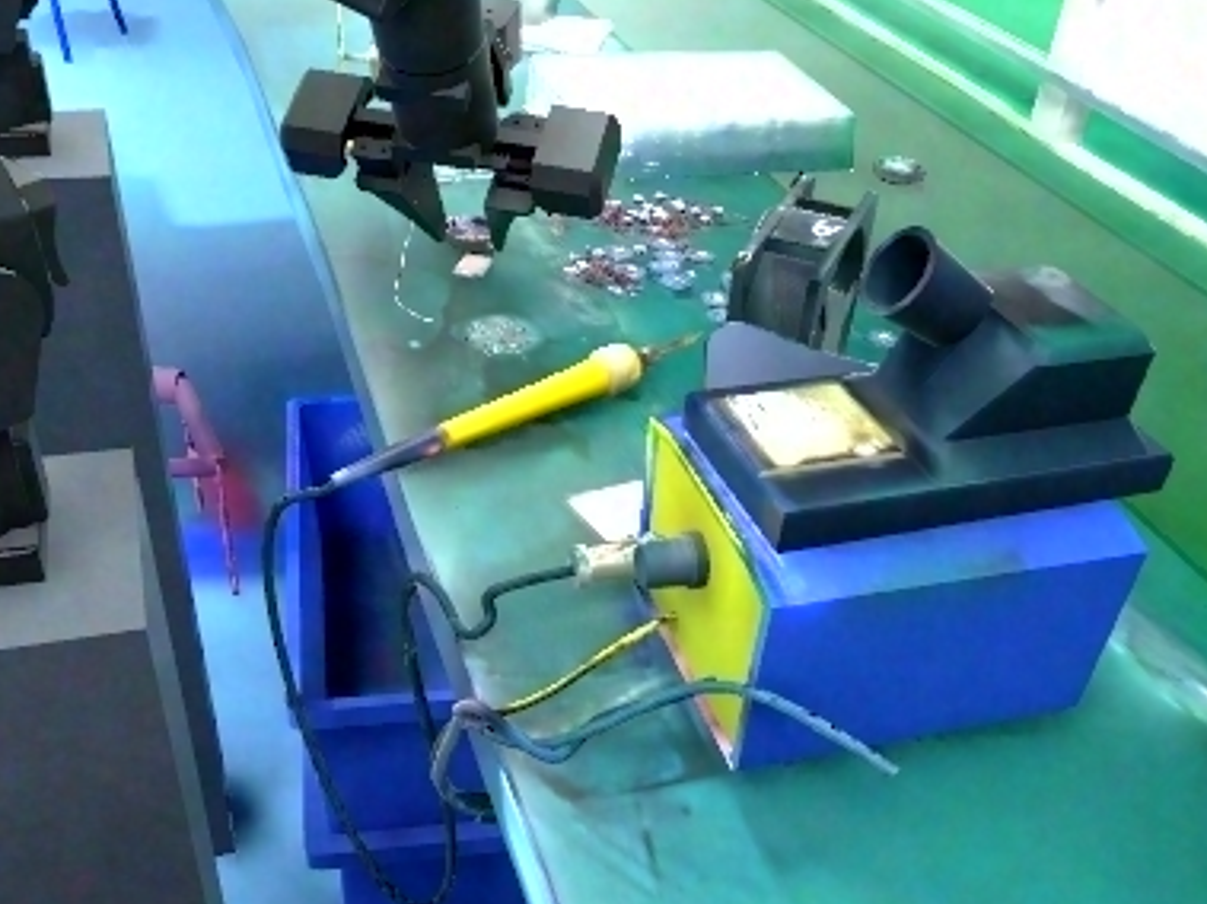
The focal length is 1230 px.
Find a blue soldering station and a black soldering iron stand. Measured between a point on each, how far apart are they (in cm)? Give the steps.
Blue soldering station: at (985, 606), depth ≈ 44.3 cm
Black soldering iron stand: at (823, 463), depth ≈ 43.4 cm
Gap in the image plane ≈ 7.8 cm
Depth gap = 44.3 − 43.4 = 0.9 cm
Straight-line distance = √(gap in the image plane² + depth gap²) = √(7.8² + 0.9²) = 7.9 cm
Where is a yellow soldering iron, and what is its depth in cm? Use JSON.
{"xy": [613, 377], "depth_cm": 65.9}
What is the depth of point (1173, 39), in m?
0.934
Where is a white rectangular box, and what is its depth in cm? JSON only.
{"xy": [699, 116], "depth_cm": 93.5}
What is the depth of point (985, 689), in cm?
47.6
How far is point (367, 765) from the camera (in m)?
1.074
